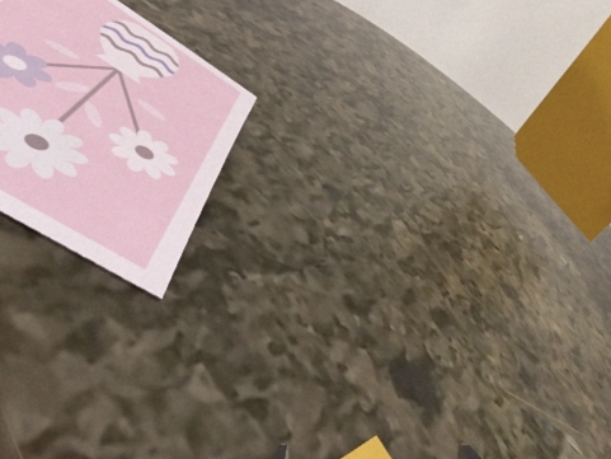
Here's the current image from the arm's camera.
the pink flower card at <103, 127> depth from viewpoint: 251 mm
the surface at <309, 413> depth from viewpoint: 214 mm
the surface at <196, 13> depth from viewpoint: 399 mm
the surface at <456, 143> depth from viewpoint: 570 mm
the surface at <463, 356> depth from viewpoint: 305 mm
